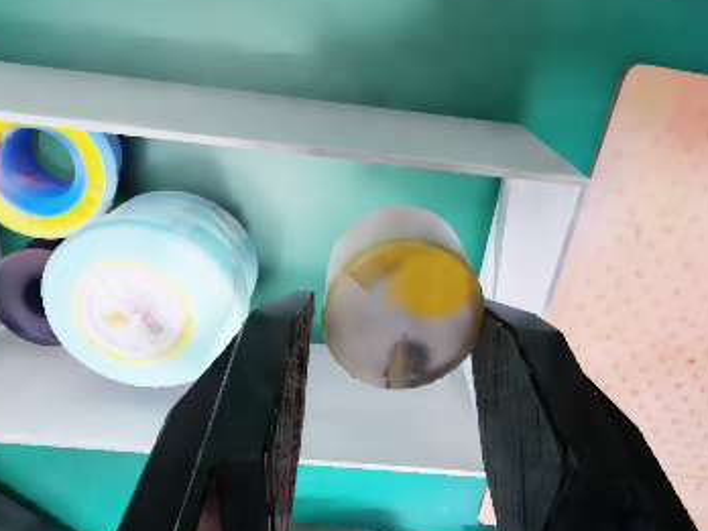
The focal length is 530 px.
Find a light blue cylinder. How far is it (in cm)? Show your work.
Location: (106, 279)
Endpoints: (79, 360), (227, 212)
Size in pixels = sqrt((227 - 79)^2 + (360 - 212)^2) = 209 px
Physical size ≈ 5.8 cm
Depth = focal length * physical size / size in pixels = 530 * 5.8 / 209 = 14.7 cm
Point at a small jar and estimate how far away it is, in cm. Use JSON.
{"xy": [379, 306], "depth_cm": 9.3}
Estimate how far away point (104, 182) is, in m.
0.15
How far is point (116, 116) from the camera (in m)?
0.11
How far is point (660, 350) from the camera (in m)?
0.19
